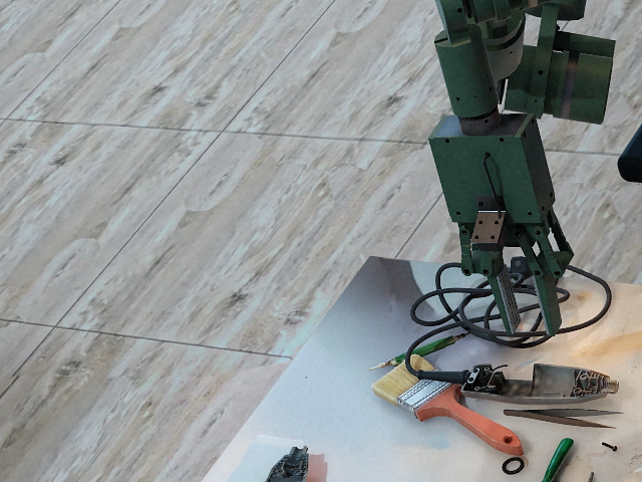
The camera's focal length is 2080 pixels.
<question>How far back from the lens is the red handled paint brush at (x=399, y=381)?
A. 1.4 m B. 2.1 m</question>
<answer>B</answer>
<question>Find the depth of the green handled screwdriver at (x=568, y=442).
A. 2.0 m B. 3.8 m C. 13.7 m D. 7.2 m</question>
<answer>A</answer>
<question>How much distance separates the camera from the tweezers at (x=552, y=413)?
A. 7.6 m B. 1.1 m C. 3.9 m D. 2.0 m</question>
<answer>D</answer>
<question>I'd like the distance from the camera to the grey power tool housing at (x=574, y=382).
A. 0.9 m B. 2.0 m</question>
<answer>B</answer>
<question>Compute the depth of the spot at (x=592, y=413) in camera coordinates.
A. 8.0 m B. 5.1 m C. 3.2 m D. 2.0 m</question>
<answer>D</answer>
<question>Tell me the distance from the viewpoint to the spot at (x=578, y=40).
A. 4.4 m B. 2.1 m C. 0.5 m D. 1.0 m</question>
<answer>B</answer>
<question>Distance from the red handled paint brush at (x=399, y=381) to the dark grey power cord at (x=470, y=329) (m)? Roughly is fine.</question>
<answer>0.1 m</answer>
<question>Under 1.1 m from the camera, the spot at (x=591, y=422)?
A. Yes B. No</question>
<answer>B</answer>
